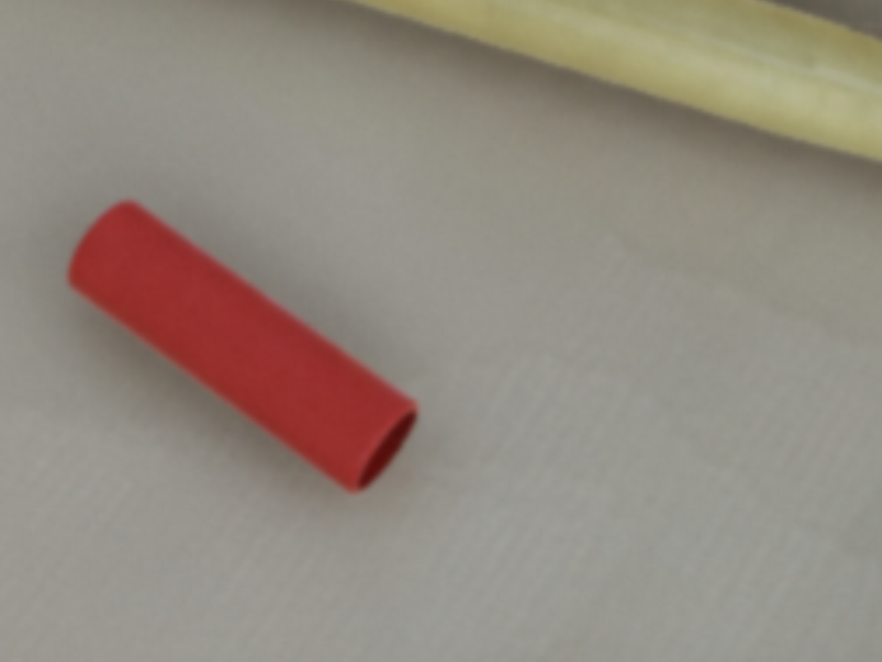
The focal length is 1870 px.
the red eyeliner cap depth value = 6.0 inches.
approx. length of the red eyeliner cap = 1.2 inches.
